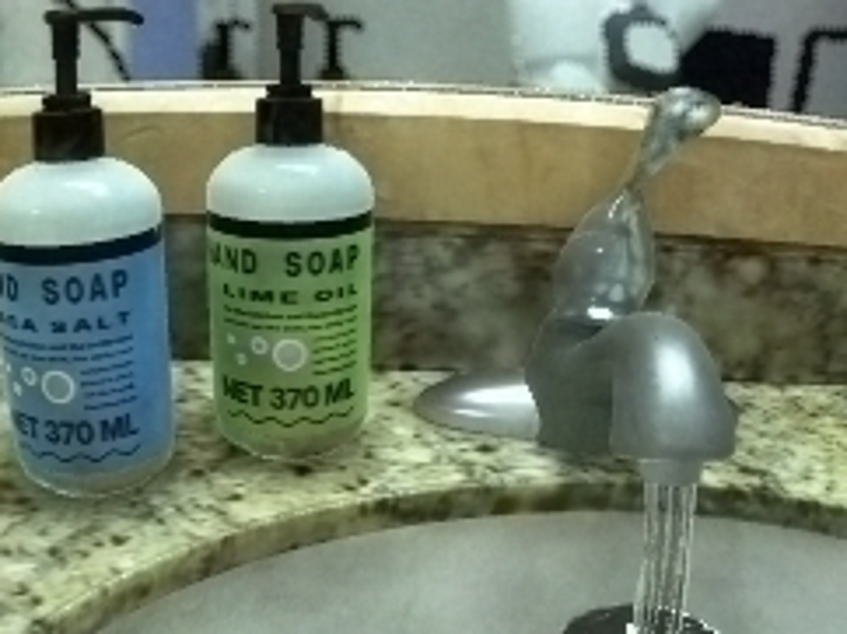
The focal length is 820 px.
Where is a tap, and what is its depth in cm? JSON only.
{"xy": [659, 415], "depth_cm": 23.5}
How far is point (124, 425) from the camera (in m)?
0.29
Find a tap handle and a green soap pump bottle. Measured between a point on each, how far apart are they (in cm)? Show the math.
Tap handle: at (607, 239), depth: about 33.1 cm
Green soap pump bottle: at (278, 373), depth: about 31.7 cm
Offset in the image plane: about 14.7 cm
Depth offset = 33.1 - 31.7 = 1.4 cm
Total distance = sqrt(offset in the image plane^2 + depth offset^2) = sqrt(14.7^2 + 1.4^2) = 14.8 cm
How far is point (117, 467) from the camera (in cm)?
29.8
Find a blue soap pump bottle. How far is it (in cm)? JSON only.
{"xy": [103, 362], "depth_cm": 28.3}
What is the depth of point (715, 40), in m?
0.37
